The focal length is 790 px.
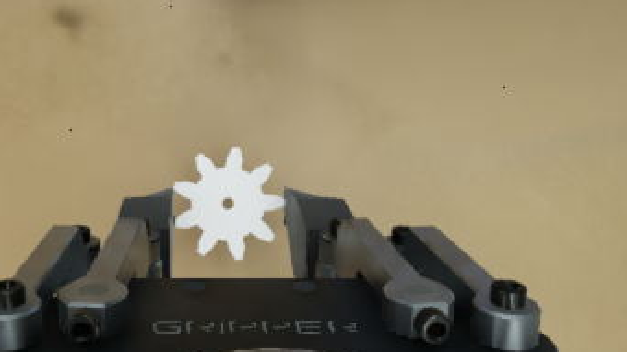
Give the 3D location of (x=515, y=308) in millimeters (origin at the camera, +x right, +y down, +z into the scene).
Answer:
(30, 20, 126)

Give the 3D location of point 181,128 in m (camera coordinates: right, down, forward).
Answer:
(-0.046, -0.017, 0.270)

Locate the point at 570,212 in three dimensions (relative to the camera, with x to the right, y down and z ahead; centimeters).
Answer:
(8.8, 1.2, 29.0)

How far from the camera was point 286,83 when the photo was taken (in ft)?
0.906

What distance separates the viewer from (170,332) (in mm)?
125

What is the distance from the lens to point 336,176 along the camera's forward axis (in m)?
0.278

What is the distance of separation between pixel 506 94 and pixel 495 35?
21 mm

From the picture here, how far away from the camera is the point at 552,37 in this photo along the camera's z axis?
0.291 meters

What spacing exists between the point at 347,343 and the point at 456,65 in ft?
0.584

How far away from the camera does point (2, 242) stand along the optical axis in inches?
10.22

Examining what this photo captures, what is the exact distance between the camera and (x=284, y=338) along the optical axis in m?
0.126

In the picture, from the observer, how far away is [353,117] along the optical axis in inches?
11.00

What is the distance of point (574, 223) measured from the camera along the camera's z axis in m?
0.290

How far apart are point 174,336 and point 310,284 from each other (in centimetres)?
3.1

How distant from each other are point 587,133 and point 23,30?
20.0cm

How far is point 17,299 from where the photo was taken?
0.378ft
